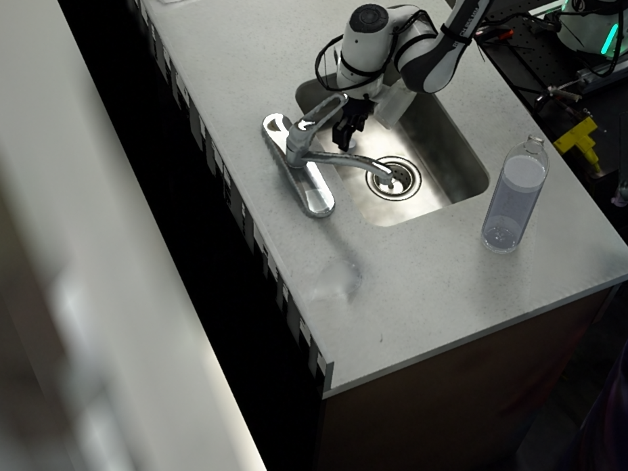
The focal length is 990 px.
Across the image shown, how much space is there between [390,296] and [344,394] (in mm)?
186

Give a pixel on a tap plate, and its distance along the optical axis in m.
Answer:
(304, 178), 1.819 m

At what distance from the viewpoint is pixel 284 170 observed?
1845mm

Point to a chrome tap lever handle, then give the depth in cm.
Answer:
[294,141], 177.8 cm

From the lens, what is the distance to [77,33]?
3.193 m

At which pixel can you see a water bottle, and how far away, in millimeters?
(520, 172), 1577 millimeters

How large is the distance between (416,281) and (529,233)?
0.782ft

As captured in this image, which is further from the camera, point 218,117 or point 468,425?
point 468,425

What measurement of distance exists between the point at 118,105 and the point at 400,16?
127.4 cm

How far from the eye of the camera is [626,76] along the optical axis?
220.5 centimetres

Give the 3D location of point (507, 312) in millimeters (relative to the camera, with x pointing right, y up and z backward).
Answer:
(333, -132, -1701)

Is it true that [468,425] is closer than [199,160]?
Yes

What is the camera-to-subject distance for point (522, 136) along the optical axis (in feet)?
6.319

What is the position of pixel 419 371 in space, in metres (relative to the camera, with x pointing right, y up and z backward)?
(0.186, -0.239, -1.734)

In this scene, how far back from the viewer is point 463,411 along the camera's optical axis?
202.3 centimetres

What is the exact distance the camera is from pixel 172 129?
230.3 cm

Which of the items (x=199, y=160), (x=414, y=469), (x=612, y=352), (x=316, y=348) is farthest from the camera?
(x=612, y=352)

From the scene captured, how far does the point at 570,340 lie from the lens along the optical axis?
195.5cm

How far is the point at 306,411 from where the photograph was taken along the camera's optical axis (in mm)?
2512

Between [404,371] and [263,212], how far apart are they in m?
0.383
